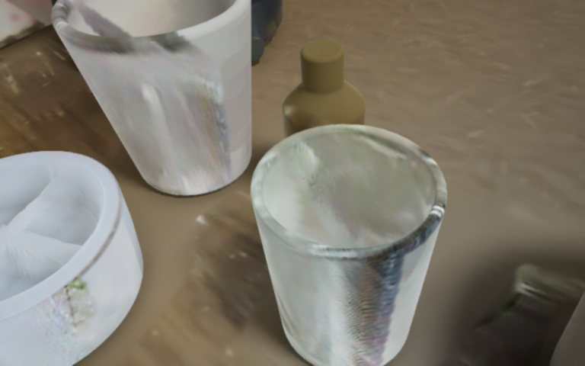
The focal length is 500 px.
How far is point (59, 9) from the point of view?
0.675 ft

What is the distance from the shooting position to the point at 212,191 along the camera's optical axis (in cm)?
24.8

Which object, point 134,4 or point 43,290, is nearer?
point 43,290

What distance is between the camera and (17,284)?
0.622 ft

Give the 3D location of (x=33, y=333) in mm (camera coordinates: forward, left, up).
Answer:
(168, 87, -50)

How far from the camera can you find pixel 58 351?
179mm

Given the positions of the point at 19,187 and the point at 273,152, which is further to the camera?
the point at 19,187

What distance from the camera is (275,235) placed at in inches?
5.24

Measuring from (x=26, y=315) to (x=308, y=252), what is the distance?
0.326 ft

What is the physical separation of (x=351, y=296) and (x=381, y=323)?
0.81 inches

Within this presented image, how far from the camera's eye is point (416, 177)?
15.5 centimetres

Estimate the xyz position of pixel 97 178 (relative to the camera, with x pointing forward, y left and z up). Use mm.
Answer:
(205, 79, 2)

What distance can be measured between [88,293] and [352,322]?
9.4 cm

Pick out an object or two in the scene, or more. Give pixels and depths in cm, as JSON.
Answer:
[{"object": "translucent glass container", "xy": [385, 197], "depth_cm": 17.2}]

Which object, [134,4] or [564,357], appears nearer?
[564,357]

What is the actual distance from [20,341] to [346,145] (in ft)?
0.414

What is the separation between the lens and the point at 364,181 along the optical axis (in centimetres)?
17.4

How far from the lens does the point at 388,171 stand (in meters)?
0.165
